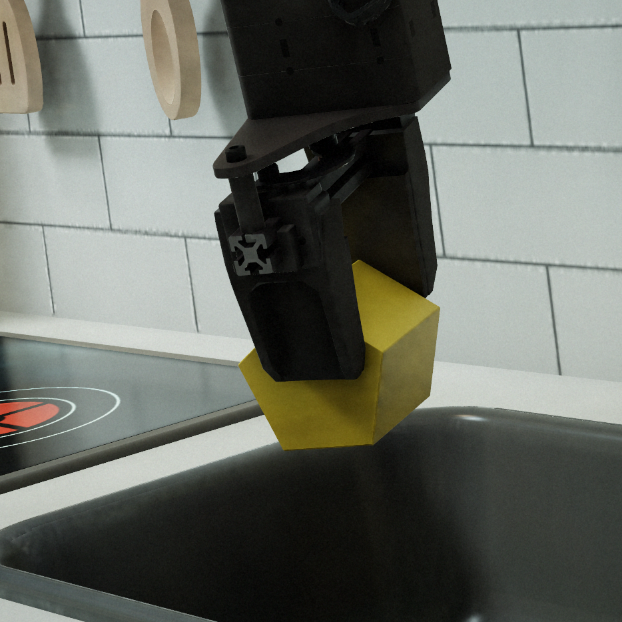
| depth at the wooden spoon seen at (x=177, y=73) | 94.1 cm |
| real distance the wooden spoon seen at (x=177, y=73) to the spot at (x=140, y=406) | 12.8 cm |
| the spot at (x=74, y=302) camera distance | 107.8 cm |
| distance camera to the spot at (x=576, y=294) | 84.3 cm |
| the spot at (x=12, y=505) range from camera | 78.6 cm |
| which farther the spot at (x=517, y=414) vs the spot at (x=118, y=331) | the spot at (x=118, y=331) |
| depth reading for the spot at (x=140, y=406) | 88.2 cm |
